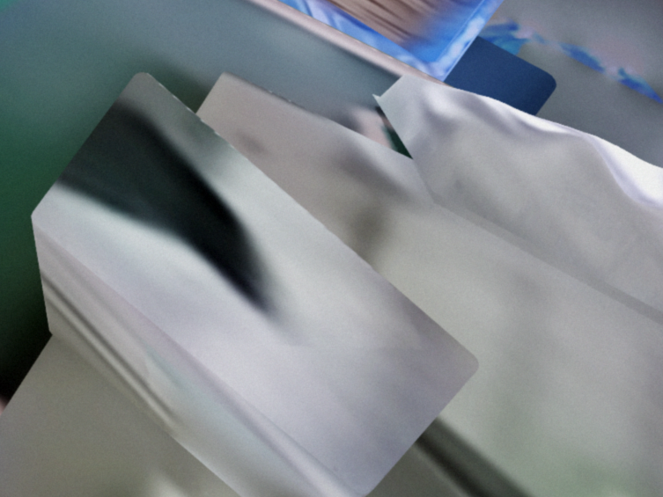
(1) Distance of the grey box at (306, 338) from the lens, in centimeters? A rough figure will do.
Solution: 19 centimeters
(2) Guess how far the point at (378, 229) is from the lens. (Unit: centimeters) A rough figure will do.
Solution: 30 centimeters
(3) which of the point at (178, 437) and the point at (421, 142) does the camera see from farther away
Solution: The point at (421, 142)
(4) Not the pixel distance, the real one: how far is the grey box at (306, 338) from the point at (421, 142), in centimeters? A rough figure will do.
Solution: 15 centimeters
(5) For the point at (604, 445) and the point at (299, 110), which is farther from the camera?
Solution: The point at (299, 110)
